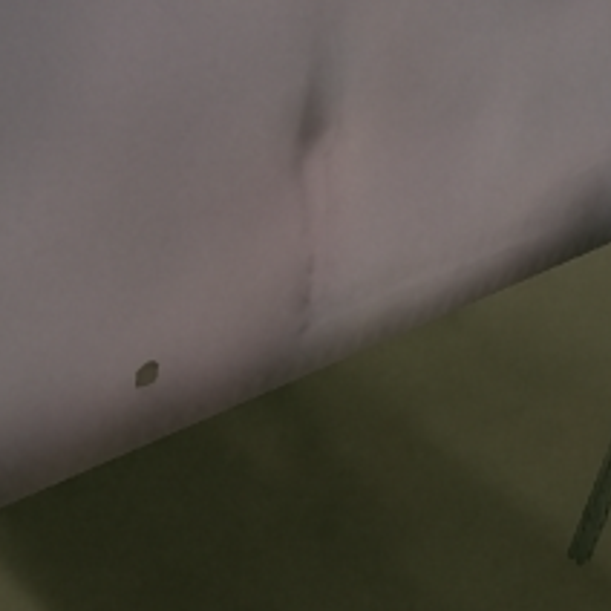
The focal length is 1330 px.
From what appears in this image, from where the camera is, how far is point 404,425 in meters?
2.344

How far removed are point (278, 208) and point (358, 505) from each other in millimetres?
1136

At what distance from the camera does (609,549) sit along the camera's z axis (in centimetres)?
215.9

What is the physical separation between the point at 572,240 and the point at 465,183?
266 mm

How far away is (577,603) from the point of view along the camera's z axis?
2.041m

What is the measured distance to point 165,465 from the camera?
2.152 meters

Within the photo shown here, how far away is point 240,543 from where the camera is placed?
2031 mm

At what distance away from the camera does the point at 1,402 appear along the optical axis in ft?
3.207

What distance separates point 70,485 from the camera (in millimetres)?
2076

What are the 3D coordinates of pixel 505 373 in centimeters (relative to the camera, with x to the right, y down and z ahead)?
(38.1, 13.0, 252.8)

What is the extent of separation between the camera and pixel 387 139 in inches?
45.21

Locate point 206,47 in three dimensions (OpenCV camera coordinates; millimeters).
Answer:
(-70, -180, 941)

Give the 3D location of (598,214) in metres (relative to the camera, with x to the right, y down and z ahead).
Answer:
(0.328, -0.101, 1.502)

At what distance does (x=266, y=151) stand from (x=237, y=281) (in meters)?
0.119

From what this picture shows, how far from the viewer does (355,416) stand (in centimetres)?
234.2
